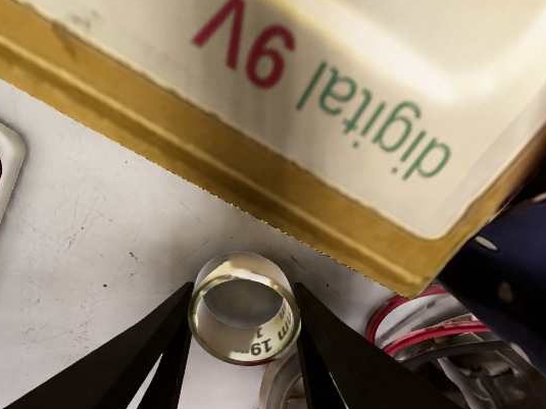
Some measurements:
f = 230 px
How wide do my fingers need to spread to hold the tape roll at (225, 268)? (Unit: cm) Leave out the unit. 4.3
